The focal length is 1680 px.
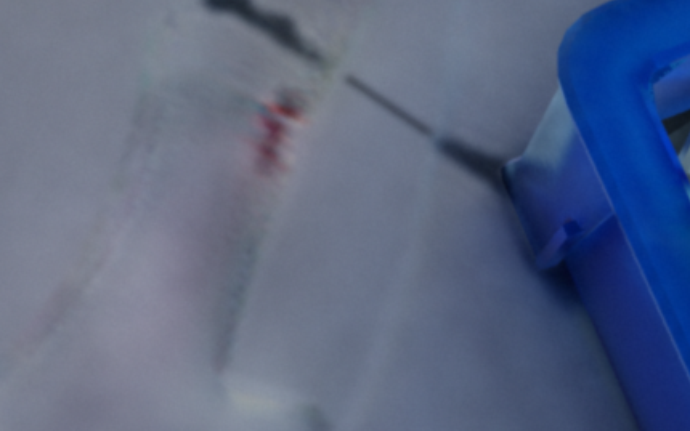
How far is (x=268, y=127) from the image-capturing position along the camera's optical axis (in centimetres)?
28.1

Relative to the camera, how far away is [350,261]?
27.6cm

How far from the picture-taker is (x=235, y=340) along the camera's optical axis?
0.27 meters

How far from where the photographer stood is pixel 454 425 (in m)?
0.27

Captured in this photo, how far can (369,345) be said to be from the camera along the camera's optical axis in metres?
0.27

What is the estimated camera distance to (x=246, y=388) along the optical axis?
27.0 centimetres

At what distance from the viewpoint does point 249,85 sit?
0.28 metres

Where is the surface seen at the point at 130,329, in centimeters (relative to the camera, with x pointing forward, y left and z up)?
(27.1, 3.5, -1.8)

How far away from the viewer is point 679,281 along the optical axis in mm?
213

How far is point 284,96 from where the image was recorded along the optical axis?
28.2 cm
